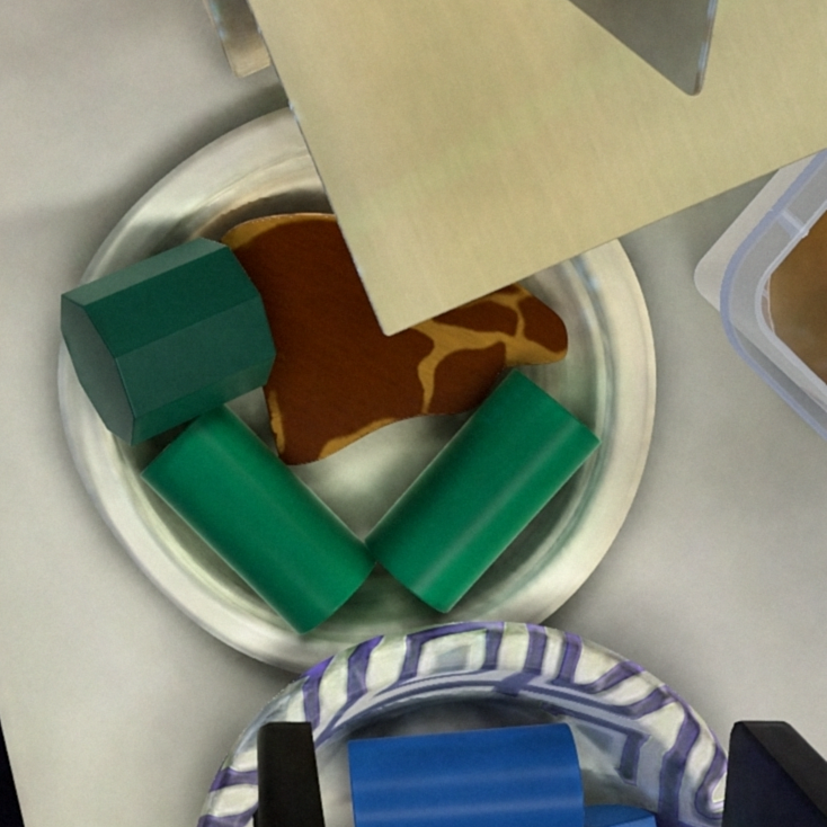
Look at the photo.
The TCP must translate sideways to align with the dark green block @ (x=197, y=355), by 0.047 m to the left.
In the wrist camera frame, the gripper points at the dark green block @ (x=197, y=355) by going up.
The off-center distance of pixel (x=704, y=756) from the gripper centerline is 0.081 m to the right.
